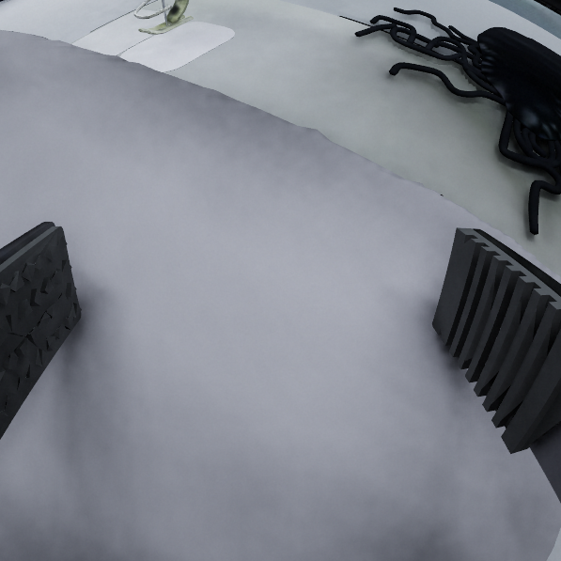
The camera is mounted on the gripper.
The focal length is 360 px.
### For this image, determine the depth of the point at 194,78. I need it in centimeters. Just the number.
12.4

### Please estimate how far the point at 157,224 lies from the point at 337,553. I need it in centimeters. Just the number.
8.6

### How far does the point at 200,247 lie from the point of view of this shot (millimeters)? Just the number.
84

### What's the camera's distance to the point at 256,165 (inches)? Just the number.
3.8

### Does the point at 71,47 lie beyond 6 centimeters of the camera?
yes

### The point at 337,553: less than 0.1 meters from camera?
yes

